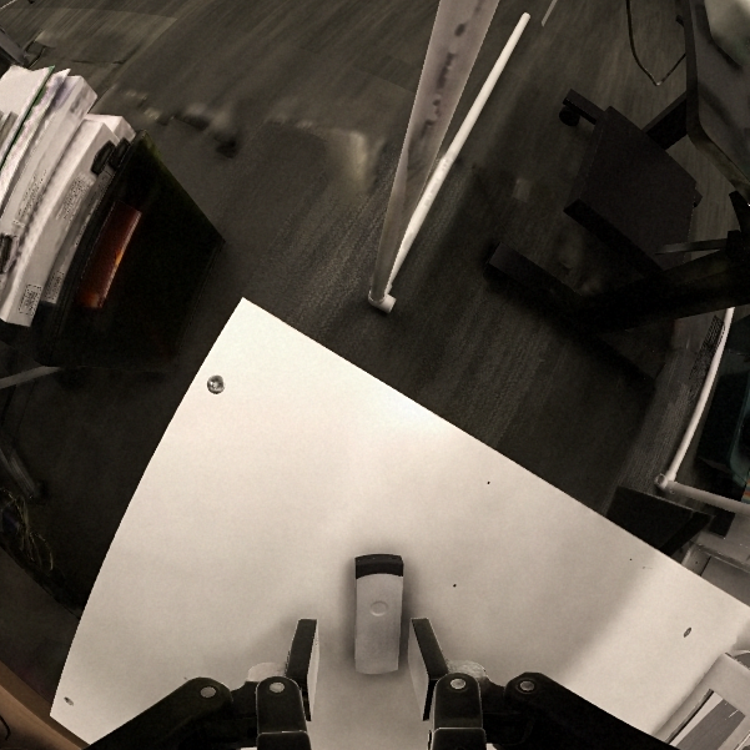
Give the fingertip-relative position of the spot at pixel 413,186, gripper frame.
Right 5.9 cm, then up 29.6 cm, then forward 22.2 cm

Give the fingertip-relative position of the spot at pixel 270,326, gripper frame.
Left 3.4 cm, then up 11.8 cm, then forward 0.7 cm

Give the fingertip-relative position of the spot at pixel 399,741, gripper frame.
Right 2.0 cm, then down 8.4 cm, then forward 1.2 cm

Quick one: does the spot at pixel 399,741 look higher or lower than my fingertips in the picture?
Lower

